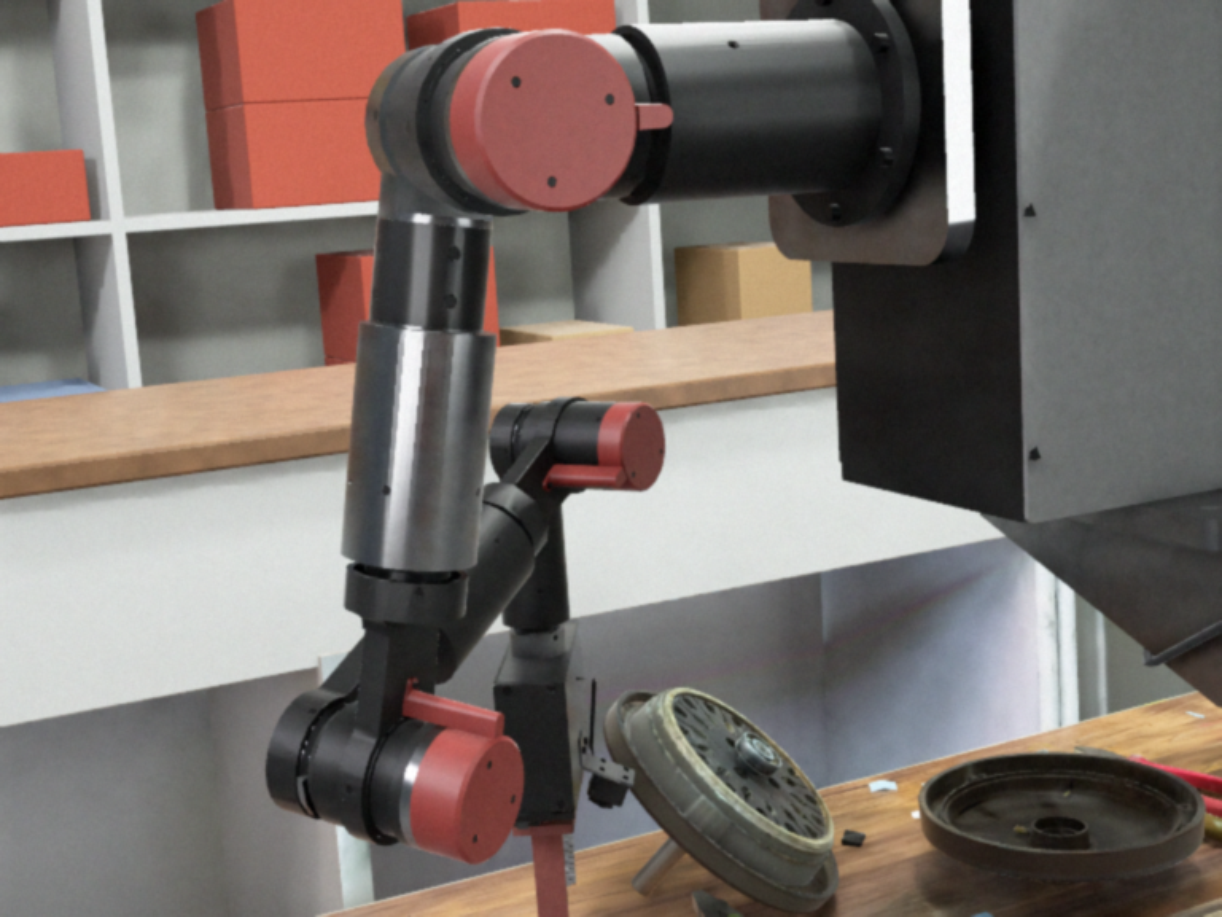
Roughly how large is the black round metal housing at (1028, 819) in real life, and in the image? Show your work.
Real span: about 19.8 cm
Opposite edges: (919, 819), (1204, 819)
Apparent span = 1204 - 919 = 285 px
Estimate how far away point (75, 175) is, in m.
2.60
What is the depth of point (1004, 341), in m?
0.84
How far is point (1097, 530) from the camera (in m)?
0.92
